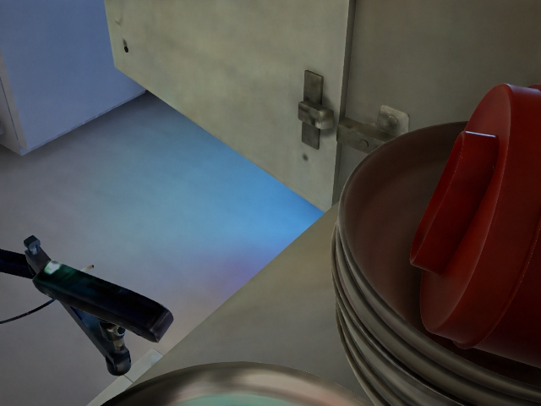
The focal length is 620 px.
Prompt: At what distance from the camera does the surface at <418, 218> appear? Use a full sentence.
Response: The z-distance from the camera to the surface at <418, 218> is 0.354 m.

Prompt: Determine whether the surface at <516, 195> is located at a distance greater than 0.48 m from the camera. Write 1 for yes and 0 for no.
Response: 0

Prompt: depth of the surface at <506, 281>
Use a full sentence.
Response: The estimated depth of the surface at <506, 281> from the camera is 0.235 m.

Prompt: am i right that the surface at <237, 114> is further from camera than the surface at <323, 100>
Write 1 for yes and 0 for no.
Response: 1

